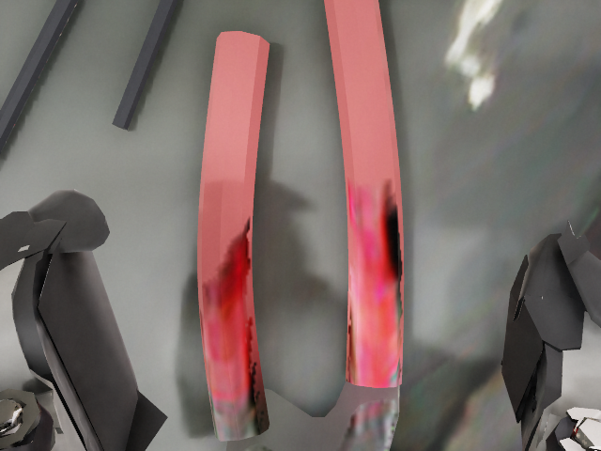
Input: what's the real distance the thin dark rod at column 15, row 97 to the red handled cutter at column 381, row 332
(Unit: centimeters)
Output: Just about 11.5 centimeters.
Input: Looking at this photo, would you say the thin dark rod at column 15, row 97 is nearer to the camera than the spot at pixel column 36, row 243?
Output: nope
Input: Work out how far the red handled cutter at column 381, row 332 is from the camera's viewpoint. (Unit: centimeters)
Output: 14.8 centimeters or so.
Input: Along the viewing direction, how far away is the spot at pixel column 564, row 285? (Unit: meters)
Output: Estimated at 0.109 meters.
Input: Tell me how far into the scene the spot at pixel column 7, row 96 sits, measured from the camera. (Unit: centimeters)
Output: The depth is 16.6 centimeters.
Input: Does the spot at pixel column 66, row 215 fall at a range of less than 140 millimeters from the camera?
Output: yep
